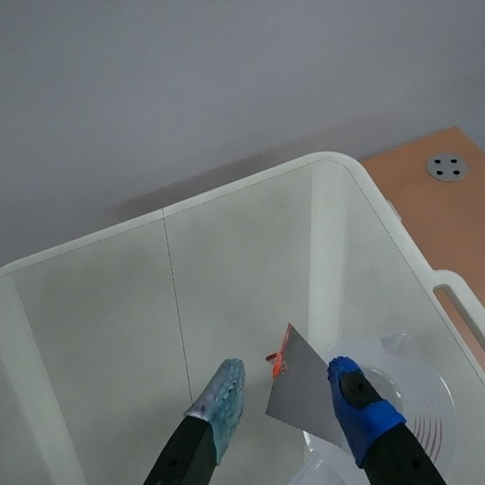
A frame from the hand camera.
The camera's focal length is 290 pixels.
Q: How far forward along the gripper's pointing direction does the metal plate at pixel column 293, row 390 sit relative to the gripper's fingertips? Use inches. Use a full sentence.
A: In the gripper's forward direction, the gap from the tips to the metal plate at pixel column 293, row 390 measures 0.3 in.
Q: Looking at this frame, how far are the fingertips from the point at column 188, row 42? Use inches. Use a full sentence.
A: From the fingertips, the distance to the point at column 188, row 42 comes to 16.9 in.
Q: Along the line the hand is pointing, how far ahead of the fingertips does the point at column 26, row 278 lie? Use inches. Use a full sentence.
A: Counting only the direction the gripper points, the point at column 26, row 278 is ahead of the jaw tips by 7.9 in.
